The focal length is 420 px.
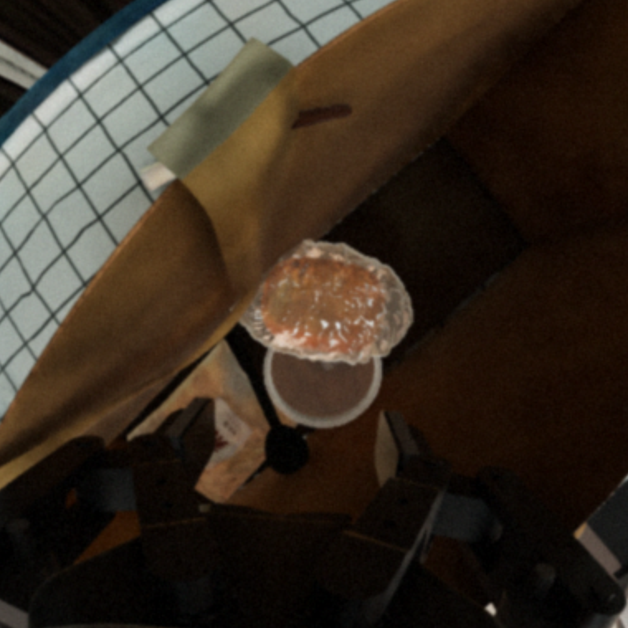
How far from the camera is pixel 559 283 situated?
0.689 feet

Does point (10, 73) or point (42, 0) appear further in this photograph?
point (10, 73)

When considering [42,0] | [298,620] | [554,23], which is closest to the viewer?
[298,620]

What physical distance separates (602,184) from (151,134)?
33.4 centimetres

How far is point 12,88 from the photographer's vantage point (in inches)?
20.62

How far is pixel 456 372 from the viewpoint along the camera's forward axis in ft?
0.777

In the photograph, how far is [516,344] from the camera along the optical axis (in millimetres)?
200

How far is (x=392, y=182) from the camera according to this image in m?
0.332

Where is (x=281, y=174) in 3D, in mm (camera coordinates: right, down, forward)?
(-8, -34, 99)

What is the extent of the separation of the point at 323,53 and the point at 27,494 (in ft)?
0.367

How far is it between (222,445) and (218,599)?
0.966ft

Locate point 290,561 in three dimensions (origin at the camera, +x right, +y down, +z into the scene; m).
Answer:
(-0.004, 0.044, 0.067)

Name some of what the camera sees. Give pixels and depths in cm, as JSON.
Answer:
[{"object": "bread", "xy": [339, 319], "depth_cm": 24.1}, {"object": "black spoon", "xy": [278, 448], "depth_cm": 30.4}]

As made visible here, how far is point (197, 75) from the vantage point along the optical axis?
32.1cm

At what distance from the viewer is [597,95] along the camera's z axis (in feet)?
0.407

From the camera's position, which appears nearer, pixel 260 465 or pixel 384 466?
pixel 384 466

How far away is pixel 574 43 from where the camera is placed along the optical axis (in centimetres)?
12.9
